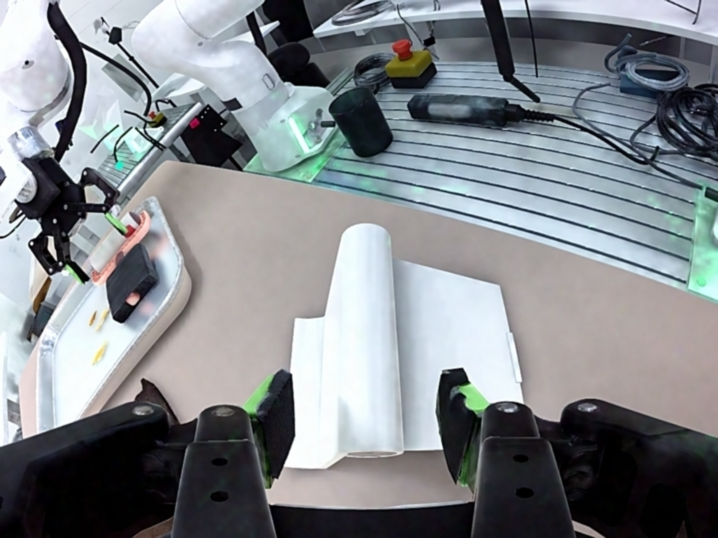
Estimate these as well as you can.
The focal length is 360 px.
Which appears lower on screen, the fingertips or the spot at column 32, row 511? the spot at column 32, row 511
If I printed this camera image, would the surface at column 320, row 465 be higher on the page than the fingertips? no
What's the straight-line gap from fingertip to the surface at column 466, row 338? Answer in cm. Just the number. 8.8
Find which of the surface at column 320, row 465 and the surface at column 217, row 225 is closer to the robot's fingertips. surface at column 320, row 465
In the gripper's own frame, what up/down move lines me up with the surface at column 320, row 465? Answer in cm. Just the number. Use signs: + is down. 6.5
